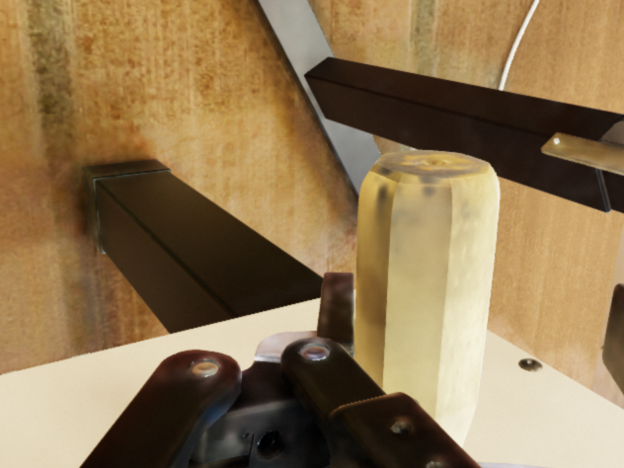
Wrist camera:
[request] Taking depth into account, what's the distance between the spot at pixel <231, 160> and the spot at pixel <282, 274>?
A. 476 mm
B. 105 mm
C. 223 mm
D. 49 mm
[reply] A
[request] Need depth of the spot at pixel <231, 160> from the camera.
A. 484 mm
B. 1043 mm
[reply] B
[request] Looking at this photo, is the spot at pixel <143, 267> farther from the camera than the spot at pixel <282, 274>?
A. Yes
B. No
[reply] A
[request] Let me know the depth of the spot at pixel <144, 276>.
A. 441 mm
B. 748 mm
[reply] B
